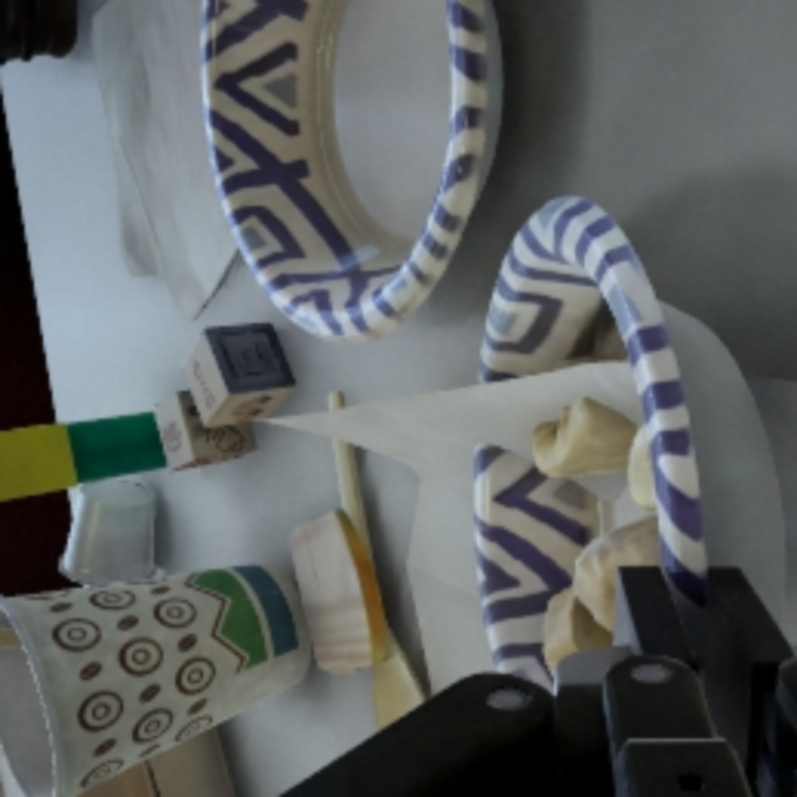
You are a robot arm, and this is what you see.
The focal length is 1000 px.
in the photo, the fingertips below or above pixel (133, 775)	above
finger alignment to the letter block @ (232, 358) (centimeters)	left 13, then up 1
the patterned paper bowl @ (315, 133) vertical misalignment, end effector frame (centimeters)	up 9
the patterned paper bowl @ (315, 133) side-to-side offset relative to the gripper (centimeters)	left 9
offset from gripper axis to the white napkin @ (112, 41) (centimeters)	left 21, then up 14
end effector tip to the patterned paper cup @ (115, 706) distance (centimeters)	28
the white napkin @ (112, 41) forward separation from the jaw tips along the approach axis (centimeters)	36
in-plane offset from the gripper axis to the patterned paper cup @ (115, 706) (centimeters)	left 17, then down 11
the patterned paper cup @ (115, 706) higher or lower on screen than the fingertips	lower
